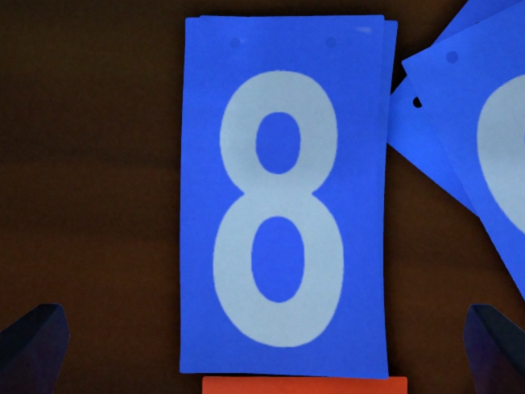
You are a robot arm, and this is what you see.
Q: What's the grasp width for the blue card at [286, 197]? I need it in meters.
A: 0.078 m
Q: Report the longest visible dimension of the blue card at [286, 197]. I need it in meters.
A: 0.139 m
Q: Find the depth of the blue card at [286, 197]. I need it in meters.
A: 0.194 m
